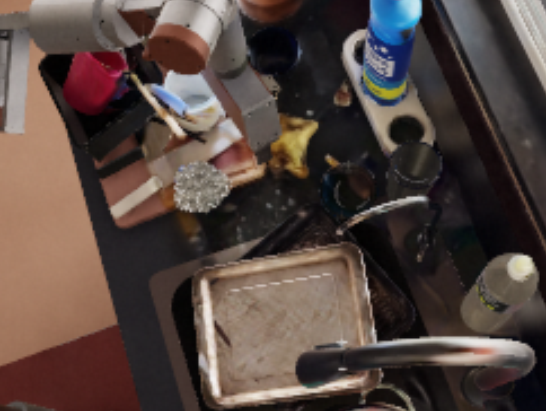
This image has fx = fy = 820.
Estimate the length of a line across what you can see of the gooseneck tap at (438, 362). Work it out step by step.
True size ≈ 24.9 cm
Opposite edges: (297, 361), (534, 364)
Apparent size = √((534 - 297)² + (364 - 361)²) = 237 px
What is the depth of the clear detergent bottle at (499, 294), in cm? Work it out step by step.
True size ≈ 6.4 cm
Opposite edges: (480, 275), (516, 311)
Apparent size = √((516 - 480)² + (311 - 275)²) = 51 px
Distance from the camera = focal length · true size / apparent size = 820 · 6.4 / 51 = 102.9 cm
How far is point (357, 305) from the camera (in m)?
1.154
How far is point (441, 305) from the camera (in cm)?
117.4
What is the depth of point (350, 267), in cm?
117.3
